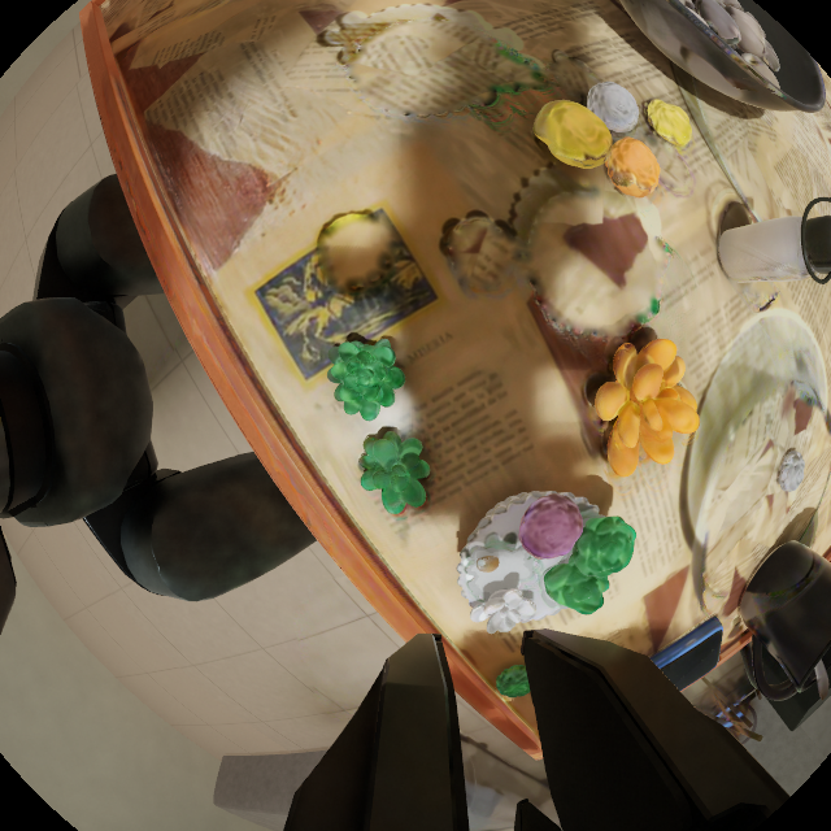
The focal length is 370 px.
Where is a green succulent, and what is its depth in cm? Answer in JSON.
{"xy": [359, 364], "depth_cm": 12.5}
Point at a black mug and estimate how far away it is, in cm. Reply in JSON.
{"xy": [770, 612], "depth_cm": 14.1}
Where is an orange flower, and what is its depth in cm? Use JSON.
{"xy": [625, 173], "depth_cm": 10.9}
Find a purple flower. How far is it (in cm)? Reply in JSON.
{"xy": [556, 529], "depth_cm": 12.0}
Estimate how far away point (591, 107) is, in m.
0.107
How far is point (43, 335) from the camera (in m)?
0.118
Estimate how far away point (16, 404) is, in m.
0.102
